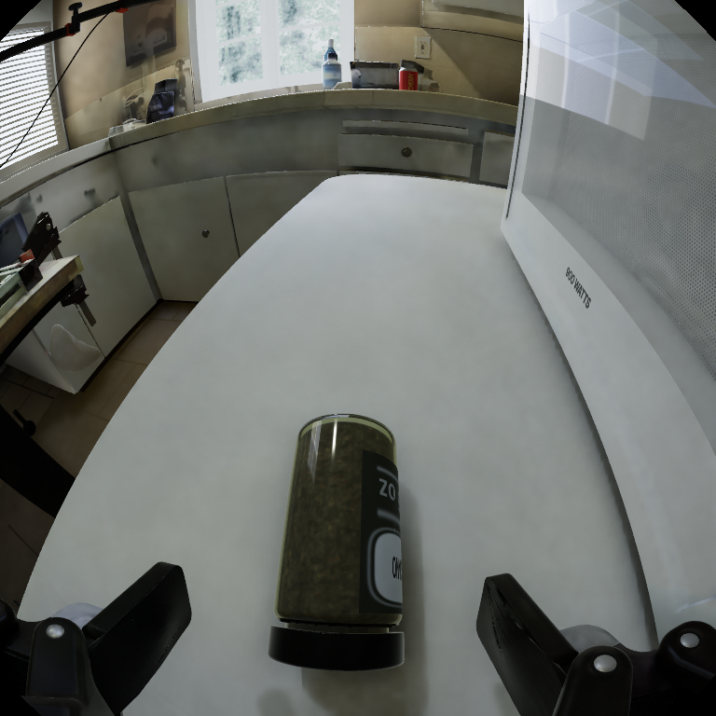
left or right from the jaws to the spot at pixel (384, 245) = right
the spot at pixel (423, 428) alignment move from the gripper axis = right: 4.3 cm; up: 3.8 cm
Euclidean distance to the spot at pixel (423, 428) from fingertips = 10.4 cm
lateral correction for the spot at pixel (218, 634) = left
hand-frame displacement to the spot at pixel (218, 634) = left: 5.0 cm; down: 4.4 cm; forward: 1.5 cm
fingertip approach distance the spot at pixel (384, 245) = 23.9 cm
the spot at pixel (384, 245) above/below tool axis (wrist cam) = up: 20.8 cm
